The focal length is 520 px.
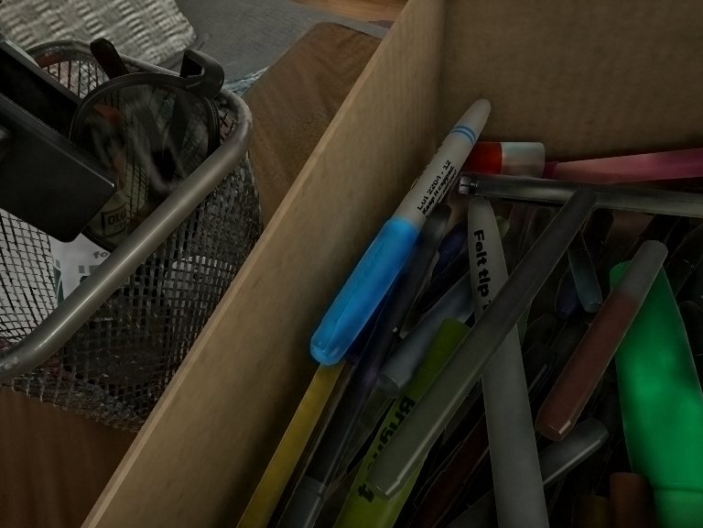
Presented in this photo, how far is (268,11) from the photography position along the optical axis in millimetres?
1355

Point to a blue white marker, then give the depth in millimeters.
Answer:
(462, 138), 197 millimeters

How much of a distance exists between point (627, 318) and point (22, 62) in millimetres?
167

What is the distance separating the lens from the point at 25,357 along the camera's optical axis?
10.4 cm

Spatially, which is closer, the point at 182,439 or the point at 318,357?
the point at 182,439

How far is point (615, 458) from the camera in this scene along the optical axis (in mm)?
149

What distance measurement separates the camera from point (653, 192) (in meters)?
0.17

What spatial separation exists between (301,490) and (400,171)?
12.8cm

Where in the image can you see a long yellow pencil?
(286, 453)

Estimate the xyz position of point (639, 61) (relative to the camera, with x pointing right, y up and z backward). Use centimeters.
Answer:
(10.3, 7.2, -19.1)

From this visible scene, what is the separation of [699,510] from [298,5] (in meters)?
1.47

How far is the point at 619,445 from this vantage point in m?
0.15

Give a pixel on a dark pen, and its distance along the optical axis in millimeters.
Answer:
(319, 476), 125 millimeters

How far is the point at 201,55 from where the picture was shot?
0.443ft

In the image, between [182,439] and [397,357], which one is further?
[397,357]

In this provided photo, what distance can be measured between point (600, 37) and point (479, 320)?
4.96 inches

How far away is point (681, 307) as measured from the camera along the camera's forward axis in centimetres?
16.9

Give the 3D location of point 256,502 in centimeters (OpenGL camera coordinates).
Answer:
(-2.3, -5.8, -12.5)

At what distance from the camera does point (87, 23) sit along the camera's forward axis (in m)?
1.12
